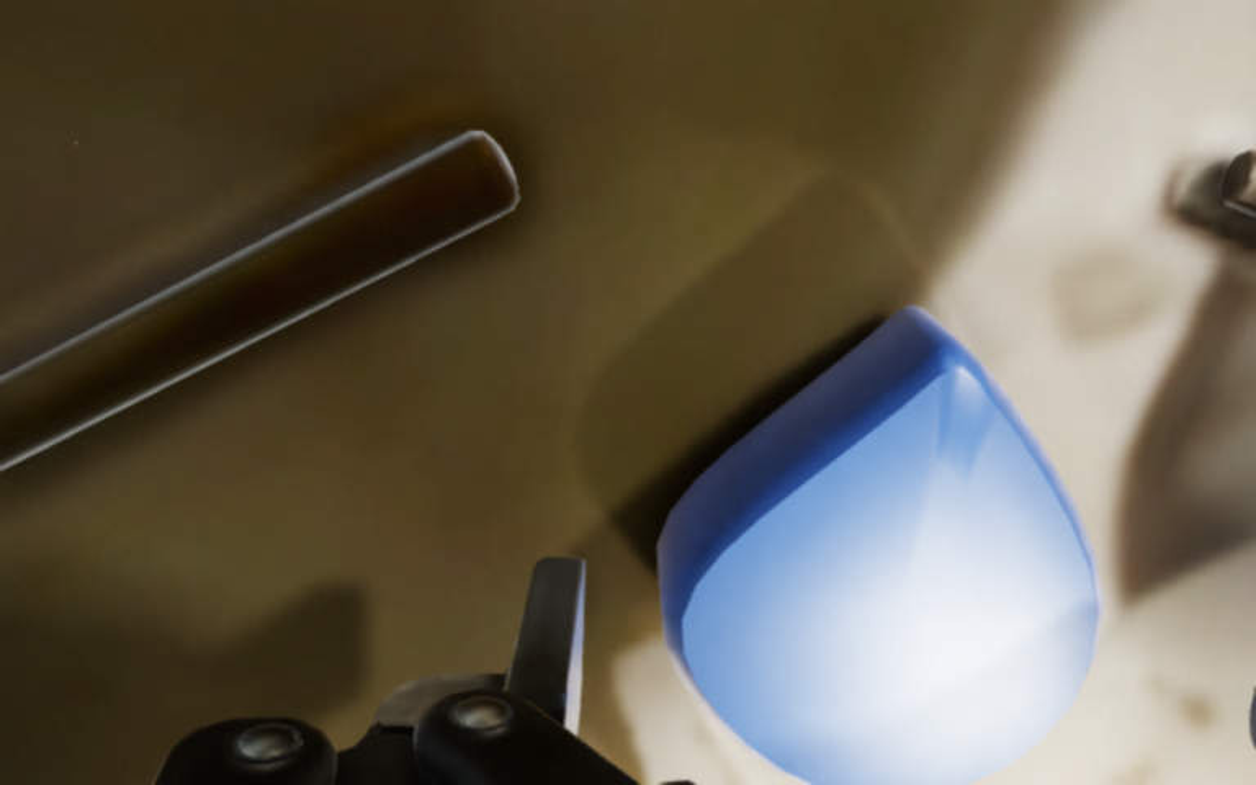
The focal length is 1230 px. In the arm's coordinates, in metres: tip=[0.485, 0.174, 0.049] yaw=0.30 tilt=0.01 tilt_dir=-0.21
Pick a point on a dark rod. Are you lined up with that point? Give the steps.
Dark rod: at (62, 398)
Spot straight below the gripper: (896, 584)
Gap right in the image ≈ -0.125 m
Gap up in the image ≈ 0.017 m
Image right, in the arm's axes = (cos(yaw), sin(yaw)) = (cos(0.30), sin(0.30)) = (0.955, 0.296)
Image up, in the arm's axes = (-sin(yaw), cos(yaw)) = (-0.296, 0.955)
Move = gap right × image right + gap up × image up = -0.125 × (0.955, 0.296) + 0.017 × (-0.296, 0.955) = (-0.124, -0.021) m
Goal = tip + move = (0.485, 0.174) + (-0.124, -0.021) = (0.361, 0.153) m
Length of the move = √((-0.124)² + (-0.021)²) = 0.126 m
Lined up (within 0.02 m)? 0.126 ≥ 0.02, so no
